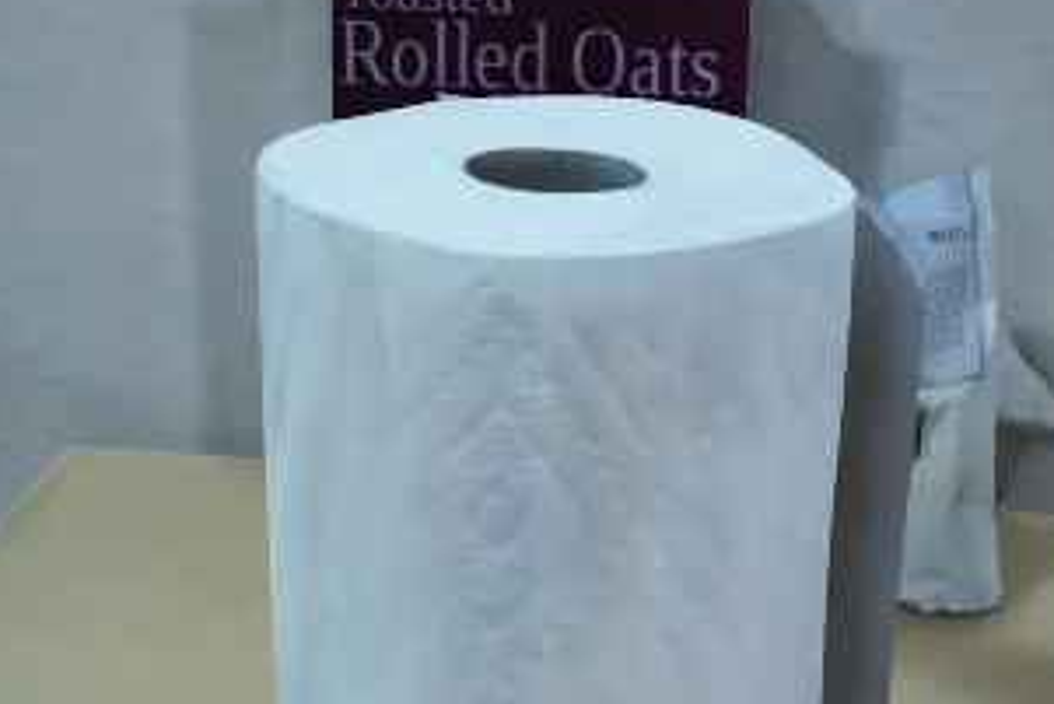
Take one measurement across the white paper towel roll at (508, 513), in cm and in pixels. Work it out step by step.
True span ~ 15.5 cm
Edges: (269, 513), (906, 513)
Apparent span = 906 - 269 = 637 px
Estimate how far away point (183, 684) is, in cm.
91.5
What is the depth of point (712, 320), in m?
0.49
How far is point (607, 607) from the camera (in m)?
0.51
